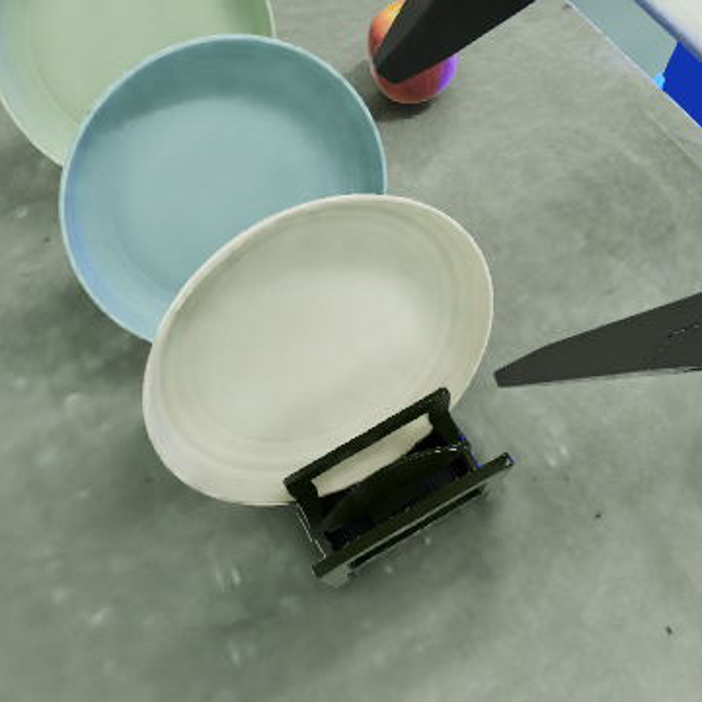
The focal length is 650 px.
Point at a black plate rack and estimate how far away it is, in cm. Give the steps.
Pixel: (414, 486)
Edges: (308, 534), (467, 439)
Size in the image = √((467 - 308)² + (534 - 439)²) = 185 px
Actual size ≈ 11.2 cm
Distance from the camera = focal length · actual size / size in the image = 650 · 11.2 / 185 = 39.4 cm
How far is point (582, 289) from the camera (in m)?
0.46
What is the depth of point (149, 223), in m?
0.39
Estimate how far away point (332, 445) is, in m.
0.41
